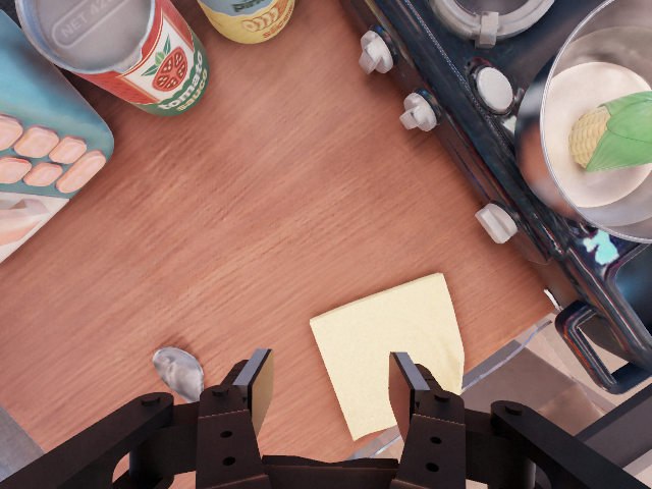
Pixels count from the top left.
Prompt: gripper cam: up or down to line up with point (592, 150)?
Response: Up in the wrist-cam view.

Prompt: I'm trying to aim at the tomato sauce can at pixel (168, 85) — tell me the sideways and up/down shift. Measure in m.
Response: 0.097 m to the left and 0.147 m up, then it's aligned.

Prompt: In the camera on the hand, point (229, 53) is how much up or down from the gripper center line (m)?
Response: Looks like 0.186 m up.

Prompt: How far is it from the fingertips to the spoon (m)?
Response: That's about 0.175 m.

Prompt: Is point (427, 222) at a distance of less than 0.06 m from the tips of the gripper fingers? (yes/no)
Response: No

